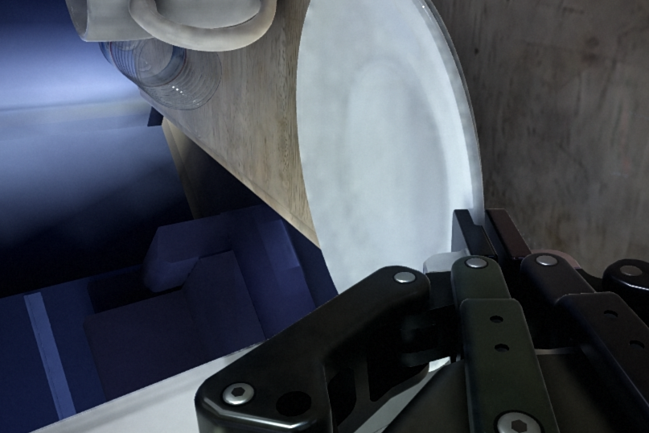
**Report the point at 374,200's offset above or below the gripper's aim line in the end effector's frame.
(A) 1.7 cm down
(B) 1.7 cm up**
A

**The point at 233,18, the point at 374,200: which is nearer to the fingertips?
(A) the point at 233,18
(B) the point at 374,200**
B

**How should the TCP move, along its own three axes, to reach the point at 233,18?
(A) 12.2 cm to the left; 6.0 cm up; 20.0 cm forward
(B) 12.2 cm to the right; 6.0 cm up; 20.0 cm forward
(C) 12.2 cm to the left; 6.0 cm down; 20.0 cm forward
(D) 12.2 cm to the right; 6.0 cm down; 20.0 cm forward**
A

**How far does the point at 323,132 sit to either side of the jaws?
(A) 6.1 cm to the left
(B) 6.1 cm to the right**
A

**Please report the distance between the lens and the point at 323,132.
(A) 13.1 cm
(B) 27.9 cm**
B

